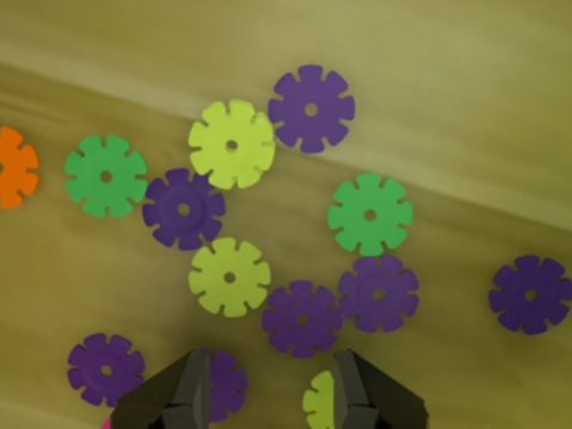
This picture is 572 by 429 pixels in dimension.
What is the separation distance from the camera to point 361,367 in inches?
6.93

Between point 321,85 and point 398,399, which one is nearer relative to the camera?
point 398,399

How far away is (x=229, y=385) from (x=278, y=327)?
3.3 centimetres

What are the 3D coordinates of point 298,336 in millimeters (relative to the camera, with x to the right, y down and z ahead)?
(5, 49, 216)

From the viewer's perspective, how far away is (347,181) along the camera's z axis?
0.671 ft

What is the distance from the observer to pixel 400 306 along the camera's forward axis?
0.698ft

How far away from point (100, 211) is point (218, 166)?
0.050 m

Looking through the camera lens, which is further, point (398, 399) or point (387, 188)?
point (387, 188)

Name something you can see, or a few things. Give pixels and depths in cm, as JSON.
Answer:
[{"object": "green snowflake block", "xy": [97, 200], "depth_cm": 20.7}, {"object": "purple snowflake block", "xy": [292, 101], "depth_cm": 20.0}, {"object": "lime snowflake block", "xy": [227, 165], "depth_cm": 20.2}]

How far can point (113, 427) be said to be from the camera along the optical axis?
0.462ft

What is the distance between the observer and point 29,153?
0.670ft

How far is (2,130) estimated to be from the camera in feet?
0.665

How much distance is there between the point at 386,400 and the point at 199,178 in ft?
0.345

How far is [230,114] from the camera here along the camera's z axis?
0.658ft

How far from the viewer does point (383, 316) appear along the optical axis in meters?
0.214

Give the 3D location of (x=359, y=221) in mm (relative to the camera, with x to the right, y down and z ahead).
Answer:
(28, 3, 207)

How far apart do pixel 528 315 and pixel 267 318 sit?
0.340ft

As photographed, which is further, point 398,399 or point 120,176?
point 120,176
